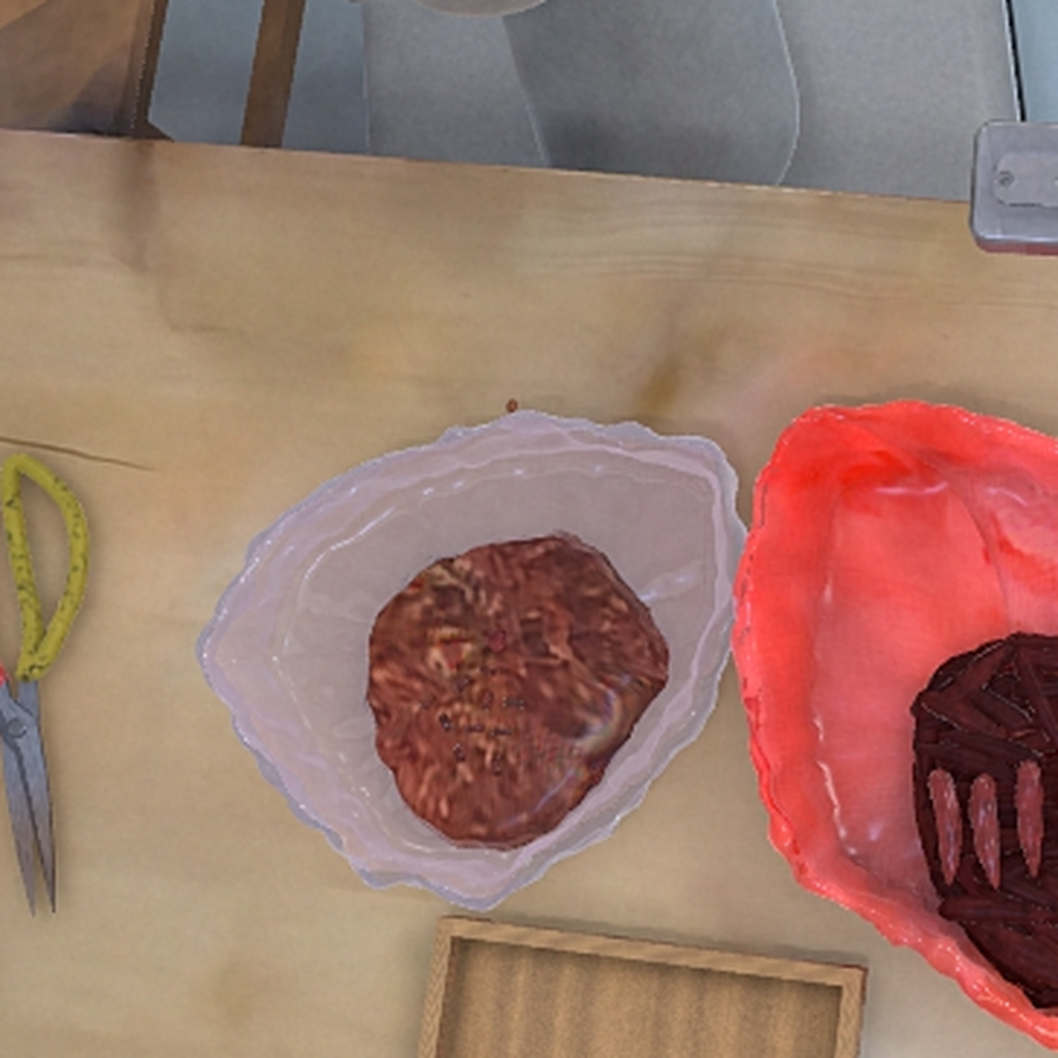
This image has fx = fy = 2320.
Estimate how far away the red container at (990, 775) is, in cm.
101.9
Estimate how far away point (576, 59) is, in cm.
145.2
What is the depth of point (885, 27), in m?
1.661
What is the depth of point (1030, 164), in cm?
77.5
